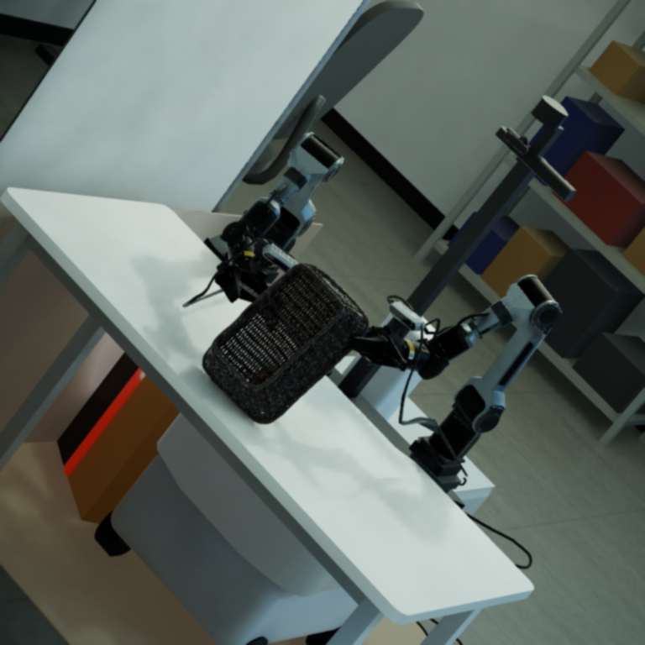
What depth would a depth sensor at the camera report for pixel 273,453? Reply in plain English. It's about 4.47 metres away.
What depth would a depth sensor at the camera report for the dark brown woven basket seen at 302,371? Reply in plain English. It's about 4.51 metres away.
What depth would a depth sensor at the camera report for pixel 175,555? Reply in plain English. It's about 5.26 metres away.
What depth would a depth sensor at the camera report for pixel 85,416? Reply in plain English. It's about 5.68 metres away.
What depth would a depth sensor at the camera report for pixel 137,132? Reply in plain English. It's about 5.02 metres away.
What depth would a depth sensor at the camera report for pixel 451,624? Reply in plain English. It's about 4.78 metres away.
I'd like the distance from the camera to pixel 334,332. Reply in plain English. About 4.50 metres.
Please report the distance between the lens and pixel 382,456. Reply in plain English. Depth: 4.82 metres.
